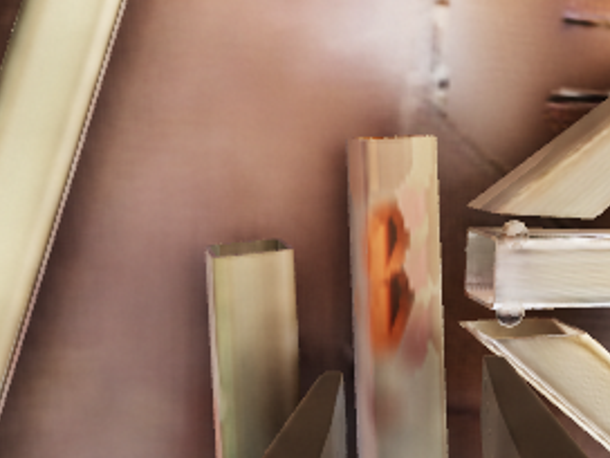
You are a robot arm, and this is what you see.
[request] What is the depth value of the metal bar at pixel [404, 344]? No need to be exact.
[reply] 12 cm.
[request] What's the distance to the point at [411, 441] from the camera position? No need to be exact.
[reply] 12 cm.
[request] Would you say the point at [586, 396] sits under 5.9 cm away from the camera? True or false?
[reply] False.
